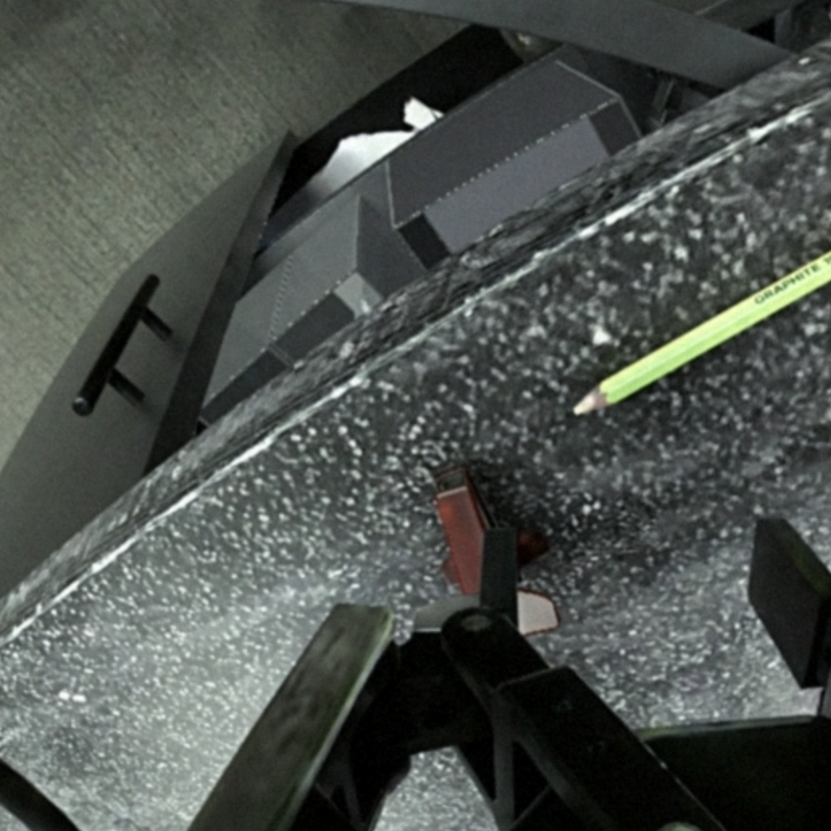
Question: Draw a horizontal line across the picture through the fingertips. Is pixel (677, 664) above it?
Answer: no

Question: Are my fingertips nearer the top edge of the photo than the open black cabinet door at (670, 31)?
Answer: no

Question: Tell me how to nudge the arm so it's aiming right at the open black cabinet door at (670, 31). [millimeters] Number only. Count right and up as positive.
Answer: +17, +133

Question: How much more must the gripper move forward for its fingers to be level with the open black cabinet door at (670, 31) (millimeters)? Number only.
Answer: 62

